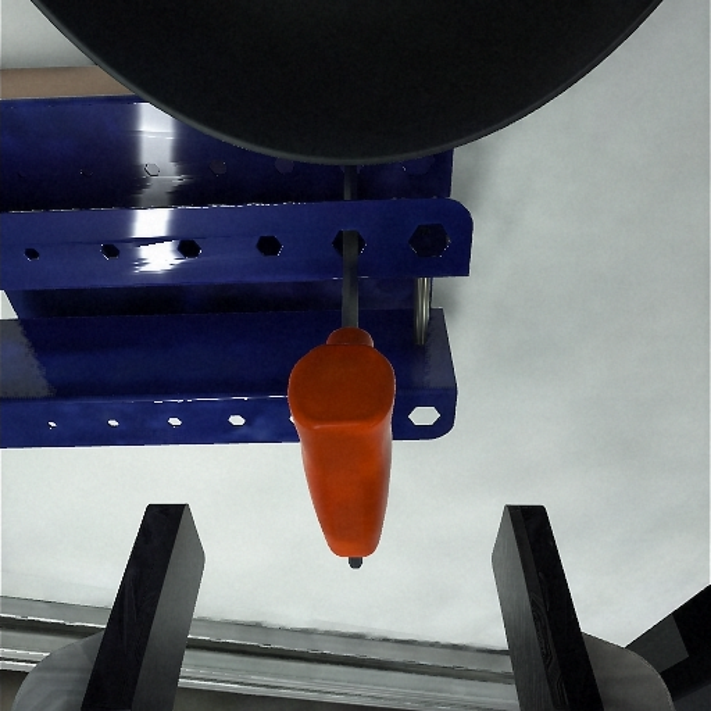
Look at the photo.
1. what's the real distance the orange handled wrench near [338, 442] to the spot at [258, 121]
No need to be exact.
~10 cm
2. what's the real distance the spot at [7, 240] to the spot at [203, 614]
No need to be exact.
~39 cm
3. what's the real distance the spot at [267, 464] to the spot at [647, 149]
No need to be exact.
~25 cm
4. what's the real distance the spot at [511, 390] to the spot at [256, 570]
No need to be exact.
~23 cm
